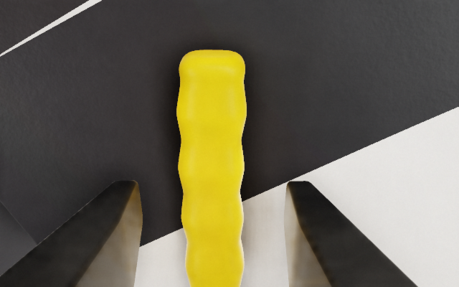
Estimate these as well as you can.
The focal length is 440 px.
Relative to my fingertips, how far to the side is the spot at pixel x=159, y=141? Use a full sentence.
The horizontal offset in the image from the tool tip to the spot at pixel x=159, y=141 is 1.2 cm left.
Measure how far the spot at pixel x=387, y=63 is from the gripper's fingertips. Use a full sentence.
The spot at pixel x=387, y=63 sits 4.4 cm from the gripper's fingertips.
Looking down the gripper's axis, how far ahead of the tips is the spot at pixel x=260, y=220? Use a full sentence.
Along the gripper's pointing direction, the spot at pixel x=260, y=220 lies ahead of the fingertips by 1.0 cm.
